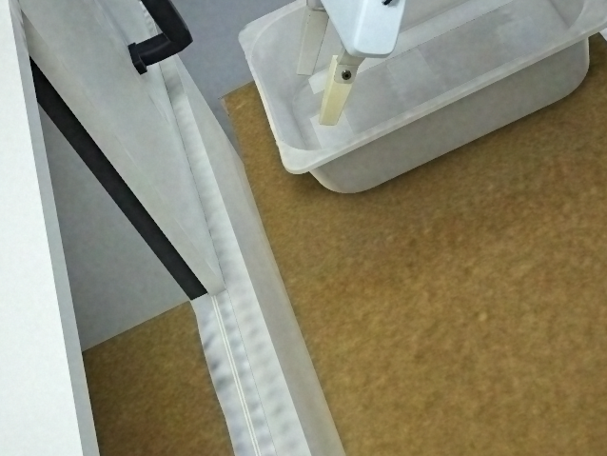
(1) What's the additional depth of the spot at pixel x=356, y=187 compared with the spot at pixel x=404, y=401?
Solution: 18.0 cm
(2) Please report the distance between the lens and the sliding cabinet door at x=113, y=100.
Solution: 94.2 cm
(3) Give me the range from the camera to the spot at pixel x=436, y=397.
Solution: 116.8 cm
(4) Is it more than 300 cm from the camera to the spot at pixel x=470, y=29? (yes/no)
Solution: No
(5) Where along the depth axis is the spot at pixel x=93, y=226, counting from the camera?
Solution: 95.2 cm
(6) What's the range from the camera to the spot at pixel x=362, y=258?
Solution: 131.2 cm
(7) From the camera, how far is the spot at pixel x=471, y=315?
Solution: 121.2 cm
